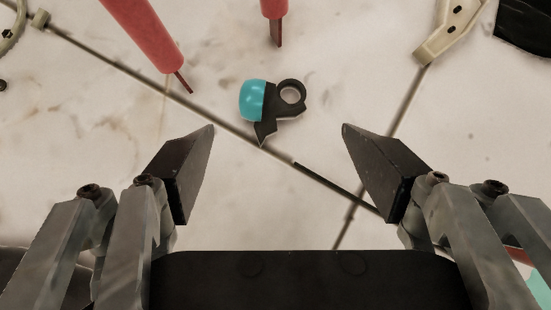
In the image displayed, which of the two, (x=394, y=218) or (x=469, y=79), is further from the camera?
(x=469, y=79)

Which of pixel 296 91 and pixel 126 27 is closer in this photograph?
pixel 126 27

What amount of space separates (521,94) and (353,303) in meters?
0.271

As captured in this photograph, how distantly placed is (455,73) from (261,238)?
8.49 inches

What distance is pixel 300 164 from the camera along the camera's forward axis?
0.193 metres

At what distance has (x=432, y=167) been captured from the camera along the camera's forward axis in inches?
7.94

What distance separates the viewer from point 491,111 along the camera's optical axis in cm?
20.9

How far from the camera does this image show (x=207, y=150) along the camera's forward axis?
0.114 m

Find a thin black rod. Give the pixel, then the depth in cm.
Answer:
(321, 178), 19.3 cm

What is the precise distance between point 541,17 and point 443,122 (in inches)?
4.76

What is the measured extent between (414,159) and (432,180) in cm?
1.7

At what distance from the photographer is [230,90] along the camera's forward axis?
198mm

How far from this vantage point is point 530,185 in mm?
204

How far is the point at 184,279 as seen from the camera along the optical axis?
0.141ft

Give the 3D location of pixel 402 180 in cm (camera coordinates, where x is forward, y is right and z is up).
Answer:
(7.7, 4.0, -0.8)

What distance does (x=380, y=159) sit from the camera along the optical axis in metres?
0.089

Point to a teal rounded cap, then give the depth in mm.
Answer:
(253, 104), 167 mm

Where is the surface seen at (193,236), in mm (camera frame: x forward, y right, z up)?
(187, -65, -63)

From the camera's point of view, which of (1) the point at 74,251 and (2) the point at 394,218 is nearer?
(1) the point at 74,251
